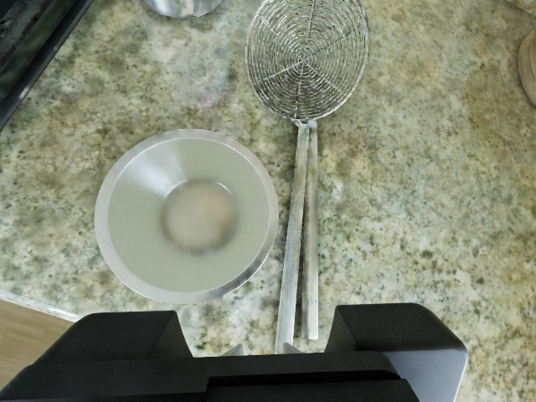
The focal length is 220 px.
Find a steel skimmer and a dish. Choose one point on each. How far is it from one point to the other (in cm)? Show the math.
Steel skimmer: pixel (311, 248), depth ≈ 22.7 cm
Dish: pixel (196, 222), depth ≈ 21.9 cm
Gap in the image plane ≈ 12.1 cm
Depth gap = 22.7 − 21.9 = 0.8 cm
Straight-line distance = √(gap in the image plane² + depth gap²) = √(12.1² + 0.8²) = 12.1 cm
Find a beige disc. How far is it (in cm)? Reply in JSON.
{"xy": [528, 86], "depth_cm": 32.9}
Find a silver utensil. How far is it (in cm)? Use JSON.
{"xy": [289, 294], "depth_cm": 21.4}
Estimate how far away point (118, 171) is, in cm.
16.9
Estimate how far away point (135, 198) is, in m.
0.188
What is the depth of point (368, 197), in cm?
26.2
